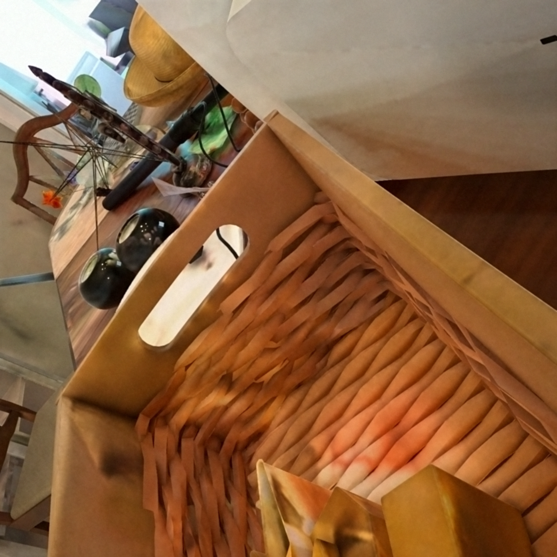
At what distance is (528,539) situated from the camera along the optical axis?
18.2 centimetres

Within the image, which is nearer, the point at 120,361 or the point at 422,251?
the point at 422,251

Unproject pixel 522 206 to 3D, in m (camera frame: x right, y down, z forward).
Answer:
(0.126, -0.037, 0.264)

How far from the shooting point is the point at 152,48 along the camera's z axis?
84.8 cm

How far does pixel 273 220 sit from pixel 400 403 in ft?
0.359

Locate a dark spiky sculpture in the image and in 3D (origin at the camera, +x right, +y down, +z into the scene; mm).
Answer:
(194, 165), at (-104, -140, 636)

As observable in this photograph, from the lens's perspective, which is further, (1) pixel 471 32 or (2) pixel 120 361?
(2) pixel 120 361

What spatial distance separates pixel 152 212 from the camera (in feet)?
1.861

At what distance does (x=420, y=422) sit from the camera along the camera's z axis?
0.774 feet

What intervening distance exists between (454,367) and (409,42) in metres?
0.141

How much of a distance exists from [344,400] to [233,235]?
0.217 metres

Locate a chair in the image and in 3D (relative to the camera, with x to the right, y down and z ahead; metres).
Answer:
(23,163), at (-0.839, -0.377, 1.688)

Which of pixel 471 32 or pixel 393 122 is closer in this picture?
pixel 471 32

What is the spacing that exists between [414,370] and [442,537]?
108 mm

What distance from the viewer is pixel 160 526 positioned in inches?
9.46

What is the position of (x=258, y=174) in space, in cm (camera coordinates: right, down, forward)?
(-1.0, -5.1, 25.0)

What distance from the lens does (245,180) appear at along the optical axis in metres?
0.250

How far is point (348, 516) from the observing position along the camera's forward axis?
0.191 m

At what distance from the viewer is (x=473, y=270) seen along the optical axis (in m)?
0.114
